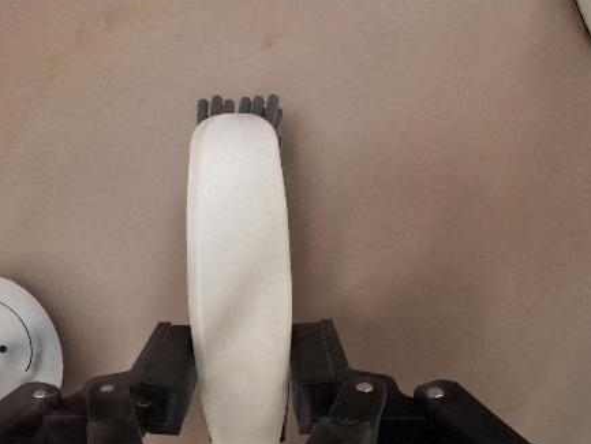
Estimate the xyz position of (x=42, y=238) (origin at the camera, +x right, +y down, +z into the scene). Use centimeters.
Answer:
(-13.2, 1.0, 21.5)

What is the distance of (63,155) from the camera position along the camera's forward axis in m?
0.22

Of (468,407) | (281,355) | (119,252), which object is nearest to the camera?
(468,407)

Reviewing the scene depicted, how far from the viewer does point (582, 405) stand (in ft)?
0.76

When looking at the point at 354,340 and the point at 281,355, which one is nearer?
the point at 281,355

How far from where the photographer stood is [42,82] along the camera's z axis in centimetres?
21.7

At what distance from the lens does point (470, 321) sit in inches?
8.99

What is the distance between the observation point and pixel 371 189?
0.744 ft

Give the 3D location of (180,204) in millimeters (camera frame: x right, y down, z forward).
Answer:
(-56, -9, 221)

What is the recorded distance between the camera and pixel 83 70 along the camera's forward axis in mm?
219

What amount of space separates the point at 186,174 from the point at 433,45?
0.15 metres

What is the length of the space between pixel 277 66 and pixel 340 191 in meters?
0.07

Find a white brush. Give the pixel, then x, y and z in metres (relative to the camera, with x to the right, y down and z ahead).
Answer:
[225,237], at (-0.023, 0.005, 0.152)

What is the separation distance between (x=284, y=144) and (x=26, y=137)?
0.462 feet

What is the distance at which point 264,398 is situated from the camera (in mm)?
149

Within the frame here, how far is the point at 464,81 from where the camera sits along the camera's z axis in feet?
0.76

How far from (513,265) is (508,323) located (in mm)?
31

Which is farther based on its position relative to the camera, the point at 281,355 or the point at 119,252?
the point at 119,252
